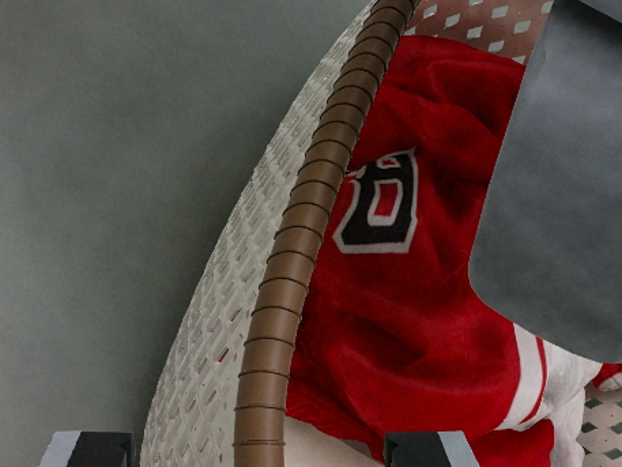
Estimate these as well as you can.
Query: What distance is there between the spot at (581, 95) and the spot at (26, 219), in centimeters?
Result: My estimate is 23.7 centimeters.
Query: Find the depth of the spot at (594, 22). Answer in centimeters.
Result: Looks like 15.1 centimeters.
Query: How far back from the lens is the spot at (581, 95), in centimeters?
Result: It's 15.2 centimeters away.
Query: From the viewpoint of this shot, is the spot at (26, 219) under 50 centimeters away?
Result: yes
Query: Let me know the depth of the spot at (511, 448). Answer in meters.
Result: Looks like 0.364 meters.
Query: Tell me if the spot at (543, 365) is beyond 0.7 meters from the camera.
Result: no
